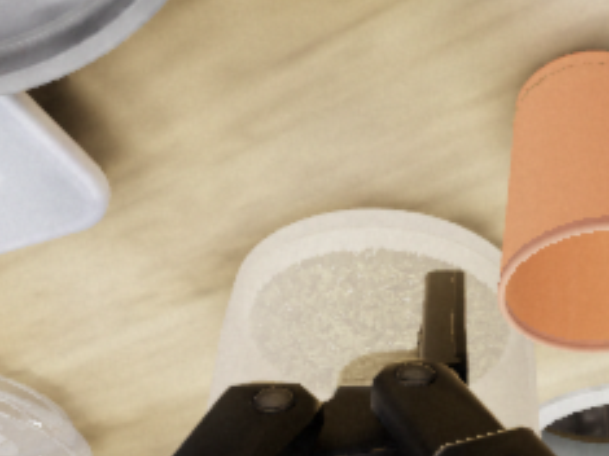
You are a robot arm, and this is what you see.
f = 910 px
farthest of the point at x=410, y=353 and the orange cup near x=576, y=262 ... orange cup near x=576, y=262
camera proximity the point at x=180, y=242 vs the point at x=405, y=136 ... point at x=405, y=136
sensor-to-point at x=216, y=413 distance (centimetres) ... 11
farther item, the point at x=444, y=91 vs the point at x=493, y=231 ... point at x=493, y=231
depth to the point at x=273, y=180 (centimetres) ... 23
